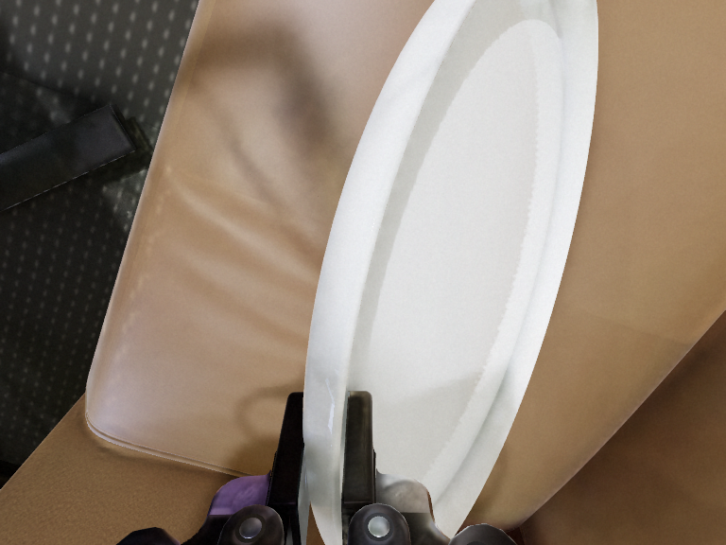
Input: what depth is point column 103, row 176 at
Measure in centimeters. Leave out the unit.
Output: 72.5
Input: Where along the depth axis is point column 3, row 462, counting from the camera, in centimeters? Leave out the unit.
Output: 95.5
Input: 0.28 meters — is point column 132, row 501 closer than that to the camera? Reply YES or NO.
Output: NO
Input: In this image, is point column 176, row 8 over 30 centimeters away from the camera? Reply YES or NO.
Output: YES
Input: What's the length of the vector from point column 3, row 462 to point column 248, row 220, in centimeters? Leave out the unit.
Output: 109.0
